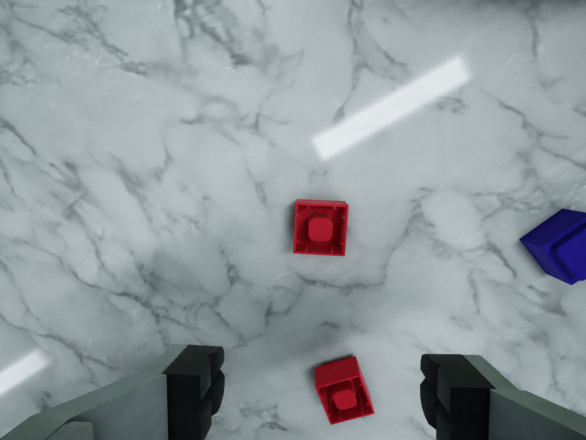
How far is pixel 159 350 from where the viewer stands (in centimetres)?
21.9

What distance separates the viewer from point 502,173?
0.585 feet

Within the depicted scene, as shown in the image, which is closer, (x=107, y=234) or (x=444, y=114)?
(x=444, y=114)

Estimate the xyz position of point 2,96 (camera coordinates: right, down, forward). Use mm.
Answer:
(-197, -84, 189)

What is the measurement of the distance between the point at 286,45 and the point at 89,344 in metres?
0.27

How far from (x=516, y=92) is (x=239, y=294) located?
22.2 cm

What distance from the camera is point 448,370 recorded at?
68 mm

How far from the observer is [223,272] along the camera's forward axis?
20.3cm

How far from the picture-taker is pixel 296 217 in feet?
0.55

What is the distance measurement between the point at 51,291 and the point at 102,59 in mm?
174

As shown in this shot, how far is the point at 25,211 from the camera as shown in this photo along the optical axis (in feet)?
0.67

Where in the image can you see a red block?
[329, 234]

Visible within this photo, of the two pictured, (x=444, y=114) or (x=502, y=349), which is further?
(x=502, y=349)

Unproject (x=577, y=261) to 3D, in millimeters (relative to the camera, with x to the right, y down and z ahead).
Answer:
(166, 24, 162)

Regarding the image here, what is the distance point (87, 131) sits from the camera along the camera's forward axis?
190mm

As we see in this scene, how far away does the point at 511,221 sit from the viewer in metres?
0.18

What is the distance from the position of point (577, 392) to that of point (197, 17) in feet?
1.21
